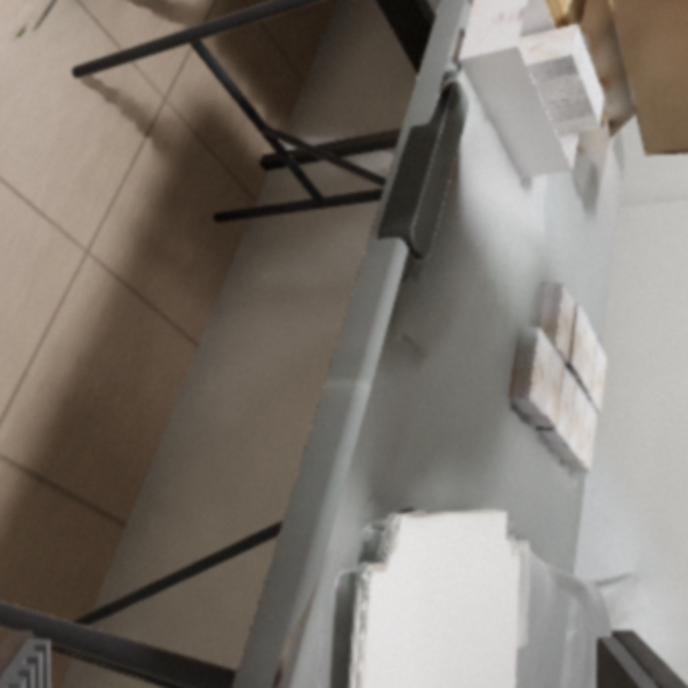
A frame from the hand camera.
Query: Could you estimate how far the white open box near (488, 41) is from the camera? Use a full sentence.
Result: Along the camera's viewing axis, the white open box near (488, 41) is 0.84 m out.
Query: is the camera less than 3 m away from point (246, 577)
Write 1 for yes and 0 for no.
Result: 1
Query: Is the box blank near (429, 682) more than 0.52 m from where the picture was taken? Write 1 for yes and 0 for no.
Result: 1
